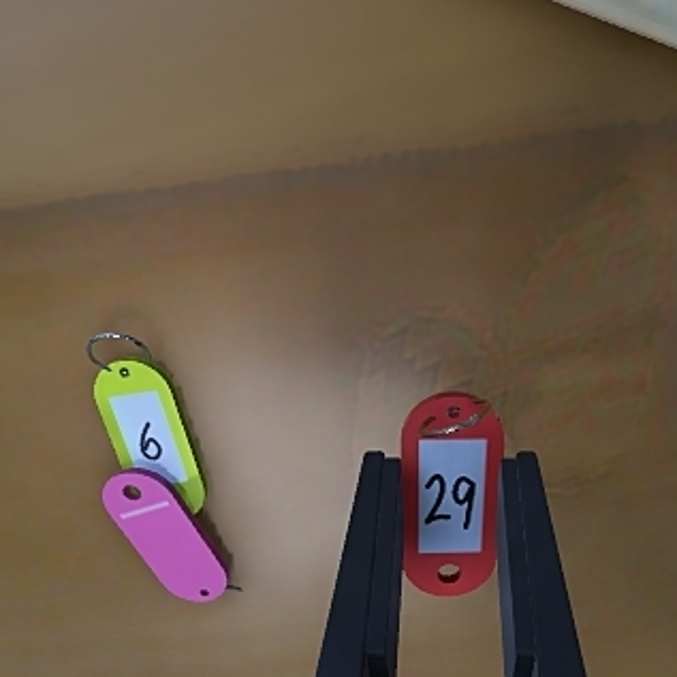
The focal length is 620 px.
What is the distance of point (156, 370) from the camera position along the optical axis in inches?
7.01

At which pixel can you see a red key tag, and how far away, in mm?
(430, 462), 123 mm

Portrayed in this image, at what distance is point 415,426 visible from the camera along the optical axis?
0.121m

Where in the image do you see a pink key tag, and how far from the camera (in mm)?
(159,511), 185 mm

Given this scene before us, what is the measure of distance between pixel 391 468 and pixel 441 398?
0.055 ft

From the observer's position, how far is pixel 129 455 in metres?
0.186

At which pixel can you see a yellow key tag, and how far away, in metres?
(144, 417), 0.182 metres

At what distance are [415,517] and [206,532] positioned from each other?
8.4 cm

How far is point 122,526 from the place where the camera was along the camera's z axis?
0.622ft

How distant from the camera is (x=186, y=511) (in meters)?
0.185

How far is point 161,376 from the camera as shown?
0.177 metres

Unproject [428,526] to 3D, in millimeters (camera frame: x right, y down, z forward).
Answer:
(19, 41, 128)

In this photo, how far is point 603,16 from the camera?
13.5 centimetres

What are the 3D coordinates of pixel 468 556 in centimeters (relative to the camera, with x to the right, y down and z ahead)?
(2.9, 4.9, 12.9)

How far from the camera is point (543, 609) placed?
90 millimetres
